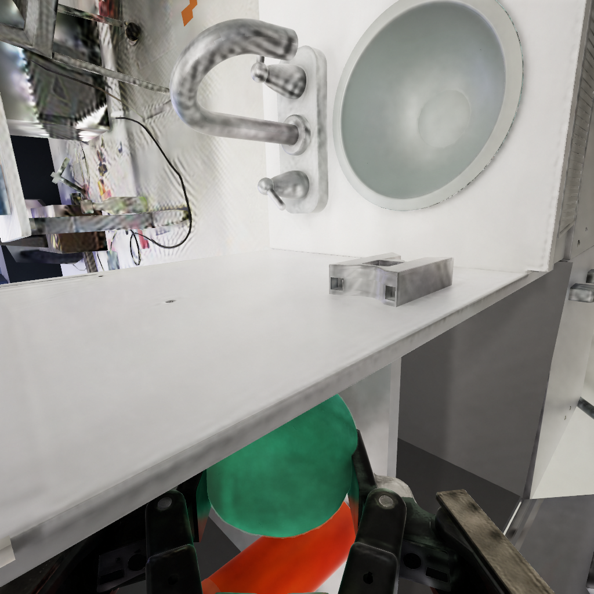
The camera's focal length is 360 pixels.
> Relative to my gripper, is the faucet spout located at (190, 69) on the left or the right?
left
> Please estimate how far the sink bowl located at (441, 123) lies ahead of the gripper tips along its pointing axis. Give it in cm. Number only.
23.1
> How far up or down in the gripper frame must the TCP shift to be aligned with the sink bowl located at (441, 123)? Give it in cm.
up 18.1
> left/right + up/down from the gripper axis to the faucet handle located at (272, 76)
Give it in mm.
left 15, up 221
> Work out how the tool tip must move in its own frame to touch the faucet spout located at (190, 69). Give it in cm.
left 6.3, up 19.2, forward 12.6
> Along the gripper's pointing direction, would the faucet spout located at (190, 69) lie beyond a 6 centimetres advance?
yep
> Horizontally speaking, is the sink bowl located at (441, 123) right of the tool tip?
yep
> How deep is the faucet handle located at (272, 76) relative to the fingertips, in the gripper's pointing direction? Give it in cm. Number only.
23.2
